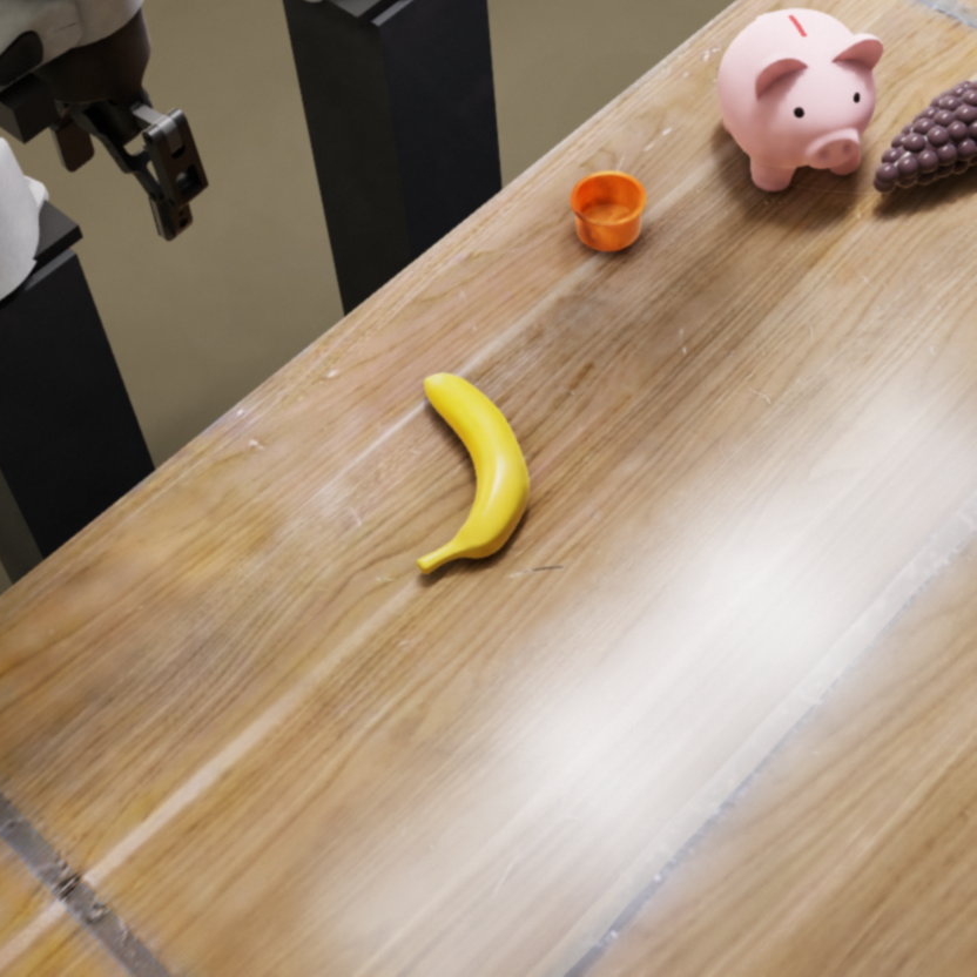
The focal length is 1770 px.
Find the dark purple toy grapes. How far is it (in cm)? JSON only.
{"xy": [942, 149], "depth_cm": 138.5}
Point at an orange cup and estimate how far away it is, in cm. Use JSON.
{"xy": [602, 208], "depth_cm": 144.4}
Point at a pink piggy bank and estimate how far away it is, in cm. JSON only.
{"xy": [826, 95], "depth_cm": 135.7}
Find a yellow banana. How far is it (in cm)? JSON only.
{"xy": [449, 398], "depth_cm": 130.8}
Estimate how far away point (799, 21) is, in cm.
139.4
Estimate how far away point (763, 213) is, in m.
1.427
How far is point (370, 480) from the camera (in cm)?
130.9
